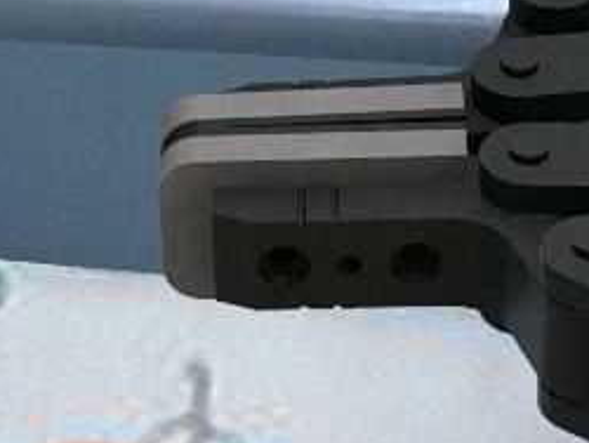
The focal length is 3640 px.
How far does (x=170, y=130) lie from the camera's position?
448mm

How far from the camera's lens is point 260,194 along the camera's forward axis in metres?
0.442

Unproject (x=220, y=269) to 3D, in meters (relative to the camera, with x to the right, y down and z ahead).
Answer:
(-0.009, 0.006, 0.445)

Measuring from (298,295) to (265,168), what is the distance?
0.65 inches

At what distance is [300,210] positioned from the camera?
0.440 meters

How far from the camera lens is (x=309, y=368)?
65.4cm

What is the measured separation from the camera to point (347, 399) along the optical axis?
2.124ft

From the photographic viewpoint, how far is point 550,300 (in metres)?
0.426

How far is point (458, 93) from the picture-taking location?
17.71 inches

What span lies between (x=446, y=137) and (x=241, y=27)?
385 millimetres

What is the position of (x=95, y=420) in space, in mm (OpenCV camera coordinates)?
(-35, 35, 643)

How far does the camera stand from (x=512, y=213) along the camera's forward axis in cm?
43.8

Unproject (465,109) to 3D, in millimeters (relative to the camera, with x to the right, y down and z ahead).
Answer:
(21, -14, 454)

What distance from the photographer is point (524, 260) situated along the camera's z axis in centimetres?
43.1
